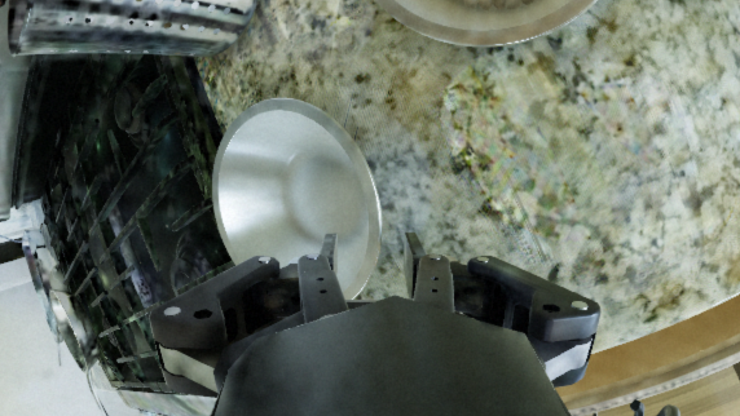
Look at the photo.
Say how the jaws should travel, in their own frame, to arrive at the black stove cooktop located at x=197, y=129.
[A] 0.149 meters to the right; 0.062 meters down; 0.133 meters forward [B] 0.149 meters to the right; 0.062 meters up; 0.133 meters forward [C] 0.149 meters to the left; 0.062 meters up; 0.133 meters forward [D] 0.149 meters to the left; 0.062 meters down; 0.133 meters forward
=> [C] 0.149 meters to the left; 0.062 meters up; 0.133 meters forward
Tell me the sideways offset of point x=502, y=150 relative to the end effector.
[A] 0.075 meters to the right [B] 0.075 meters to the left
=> [A] 0.075 meters to the right
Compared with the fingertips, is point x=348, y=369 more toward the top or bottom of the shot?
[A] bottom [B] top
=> [A] bottom
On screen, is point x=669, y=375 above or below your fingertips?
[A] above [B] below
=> [B] below
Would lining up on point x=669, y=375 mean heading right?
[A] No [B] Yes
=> [B] Yes
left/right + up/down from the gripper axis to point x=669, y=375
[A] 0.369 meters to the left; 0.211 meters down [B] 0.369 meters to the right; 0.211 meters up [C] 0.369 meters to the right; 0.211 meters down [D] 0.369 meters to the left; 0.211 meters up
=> [C] 0.369 meters to the right; 0.211 meters down
